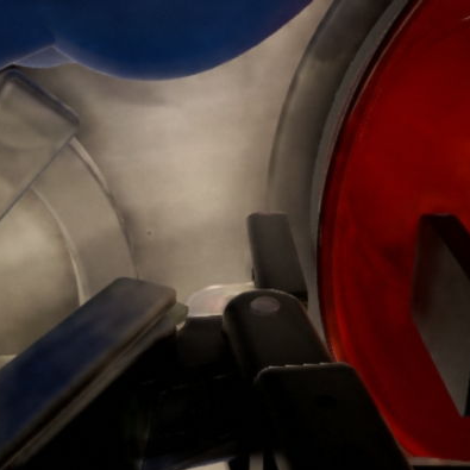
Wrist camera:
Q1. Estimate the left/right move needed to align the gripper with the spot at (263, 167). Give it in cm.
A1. Left: 1.3 cm.

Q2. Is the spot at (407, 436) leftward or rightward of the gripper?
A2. Right.

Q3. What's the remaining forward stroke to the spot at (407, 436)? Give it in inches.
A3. 0.8 in.

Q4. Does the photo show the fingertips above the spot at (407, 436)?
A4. Yes.

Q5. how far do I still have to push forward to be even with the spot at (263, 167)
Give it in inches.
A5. 1.6 in.

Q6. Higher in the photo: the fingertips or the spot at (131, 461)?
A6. The fingertips.

